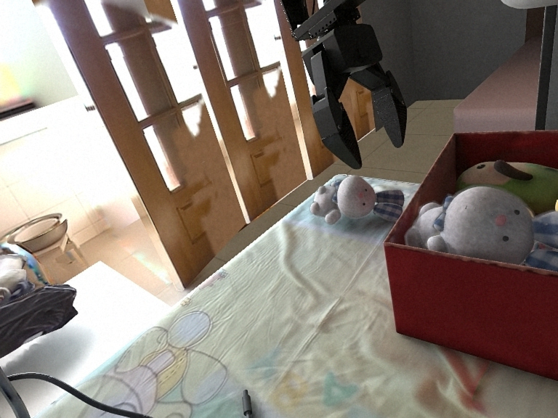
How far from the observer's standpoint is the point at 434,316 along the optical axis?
37.7 cm

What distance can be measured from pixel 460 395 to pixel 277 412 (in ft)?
0.584

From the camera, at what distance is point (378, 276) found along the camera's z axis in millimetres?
510

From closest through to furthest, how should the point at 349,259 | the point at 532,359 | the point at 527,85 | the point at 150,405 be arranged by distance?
the point at 532,359
the point at 150,405
the point at 349,259
the point at 527,85

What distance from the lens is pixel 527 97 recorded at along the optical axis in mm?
1658

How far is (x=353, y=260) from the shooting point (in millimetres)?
554

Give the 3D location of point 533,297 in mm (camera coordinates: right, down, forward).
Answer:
(210, 73, 303)

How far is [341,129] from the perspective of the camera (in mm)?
404

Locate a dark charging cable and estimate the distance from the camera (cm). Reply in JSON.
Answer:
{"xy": [17, 376], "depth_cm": 27.9}

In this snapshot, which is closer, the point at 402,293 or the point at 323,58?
the point at 402,293

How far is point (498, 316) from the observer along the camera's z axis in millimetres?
333

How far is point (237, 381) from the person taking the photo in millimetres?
420

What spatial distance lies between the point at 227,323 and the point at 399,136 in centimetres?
34.1

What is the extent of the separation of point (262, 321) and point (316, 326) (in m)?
0.075

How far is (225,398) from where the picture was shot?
0.405 meters

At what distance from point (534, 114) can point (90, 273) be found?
5.844ft

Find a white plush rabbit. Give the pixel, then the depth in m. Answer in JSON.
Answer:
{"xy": [389, 205], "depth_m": 0.610}

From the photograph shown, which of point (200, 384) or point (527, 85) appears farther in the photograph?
point (527, 85)

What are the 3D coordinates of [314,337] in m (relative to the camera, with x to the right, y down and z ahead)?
(0.043, 0.156, 0.446)
